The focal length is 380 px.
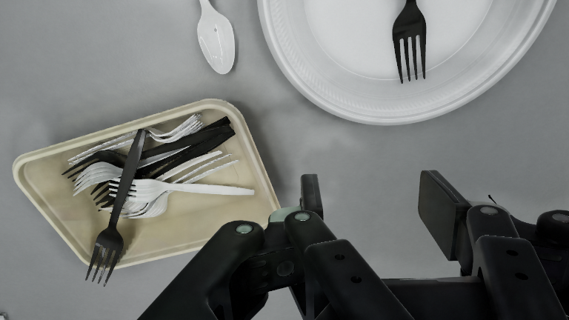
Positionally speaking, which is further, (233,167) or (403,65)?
(233,167)

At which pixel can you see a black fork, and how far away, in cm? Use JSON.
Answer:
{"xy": [104, 238], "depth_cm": 40.0}

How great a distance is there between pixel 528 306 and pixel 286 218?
0.067 m

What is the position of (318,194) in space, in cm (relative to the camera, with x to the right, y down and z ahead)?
(1.3, 1.3, 14.2)

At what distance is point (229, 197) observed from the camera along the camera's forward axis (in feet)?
1.358

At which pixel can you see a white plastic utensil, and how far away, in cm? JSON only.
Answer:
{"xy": [170, 174], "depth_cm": 38.7}

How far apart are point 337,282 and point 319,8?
0.275m

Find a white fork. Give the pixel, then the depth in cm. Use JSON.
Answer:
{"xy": [145, 194], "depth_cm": 38.0}

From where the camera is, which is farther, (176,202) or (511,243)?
(176,202)

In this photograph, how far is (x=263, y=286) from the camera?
0.120 meters

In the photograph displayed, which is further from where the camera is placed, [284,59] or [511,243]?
[284,59]

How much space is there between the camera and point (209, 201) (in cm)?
41.8

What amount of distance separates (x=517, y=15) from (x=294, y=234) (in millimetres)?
292

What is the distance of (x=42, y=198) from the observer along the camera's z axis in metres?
0.368

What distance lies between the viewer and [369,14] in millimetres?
316

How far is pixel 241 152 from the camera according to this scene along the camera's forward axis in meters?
0.384

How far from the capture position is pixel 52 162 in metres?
0.376

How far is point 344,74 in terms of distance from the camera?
1.113 feet

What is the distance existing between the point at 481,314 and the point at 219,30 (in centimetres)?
29.9

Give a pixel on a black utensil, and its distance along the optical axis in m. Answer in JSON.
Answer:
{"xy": [167, 147], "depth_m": 0.365}

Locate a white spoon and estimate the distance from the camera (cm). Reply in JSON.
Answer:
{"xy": [216, 42], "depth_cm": 33.0}

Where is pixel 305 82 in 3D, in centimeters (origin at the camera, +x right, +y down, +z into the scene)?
(1.8, -6.6, 32.6)
